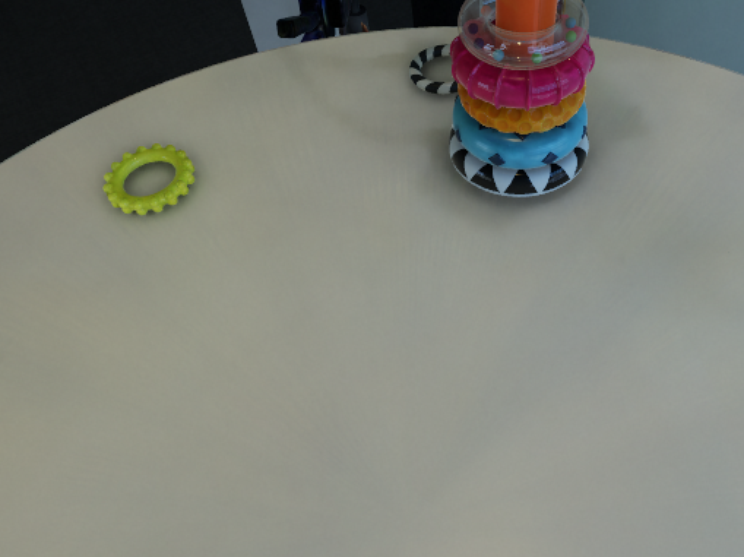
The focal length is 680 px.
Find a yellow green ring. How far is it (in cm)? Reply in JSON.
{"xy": [117, 196], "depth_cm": 50.8}
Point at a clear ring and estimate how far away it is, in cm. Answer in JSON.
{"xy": [541, 41], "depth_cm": 40.5}
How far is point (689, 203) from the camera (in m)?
0.489
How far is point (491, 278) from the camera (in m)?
0.462
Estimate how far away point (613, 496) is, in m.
0.376
